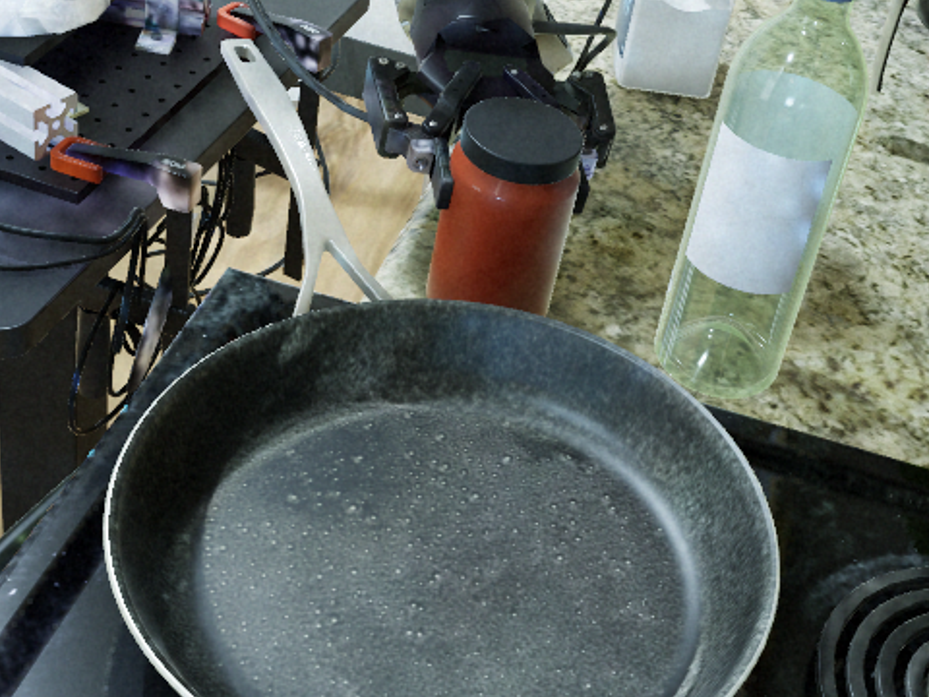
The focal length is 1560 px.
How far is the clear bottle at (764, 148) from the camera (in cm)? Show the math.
Actual size ≈ 7.3 cm
Edge pixels: (712, 131), (843, 175)
Size in the image = √((843 − 712)² + (175 − 131)²) = 138 px
Depth = focal length × actual size / size in the image = 1560 × 7.3 / 138 = 82.5 cm
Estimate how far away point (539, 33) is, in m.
0.979
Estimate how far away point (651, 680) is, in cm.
63.9
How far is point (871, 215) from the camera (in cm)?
109.1
